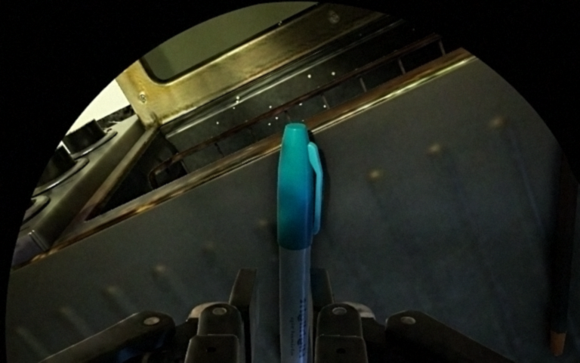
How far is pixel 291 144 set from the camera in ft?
0.653

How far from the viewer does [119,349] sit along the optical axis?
0.123 m

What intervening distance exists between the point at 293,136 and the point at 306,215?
0.035 m

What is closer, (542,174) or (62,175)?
(542,174)

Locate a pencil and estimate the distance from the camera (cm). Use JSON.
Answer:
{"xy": [563, 259], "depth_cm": 23.0}

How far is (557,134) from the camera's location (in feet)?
0.052

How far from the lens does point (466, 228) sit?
230 mm

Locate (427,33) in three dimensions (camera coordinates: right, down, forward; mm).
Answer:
(103, -111, 369)

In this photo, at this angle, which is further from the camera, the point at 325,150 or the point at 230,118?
the point at 230,118

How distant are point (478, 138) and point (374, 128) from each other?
4.6 centimetres

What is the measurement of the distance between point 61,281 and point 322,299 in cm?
15.0

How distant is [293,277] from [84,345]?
0.372 feet

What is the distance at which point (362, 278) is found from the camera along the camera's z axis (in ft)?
0.792

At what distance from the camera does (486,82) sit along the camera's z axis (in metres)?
0.203

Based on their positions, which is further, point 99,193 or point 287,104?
point 287,104

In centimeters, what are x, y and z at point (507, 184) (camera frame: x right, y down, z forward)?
(9.9, 0.2, 22.3)

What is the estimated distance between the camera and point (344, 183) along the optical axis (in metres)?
0.221

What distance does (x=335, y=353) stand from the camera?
11.1 centimetres
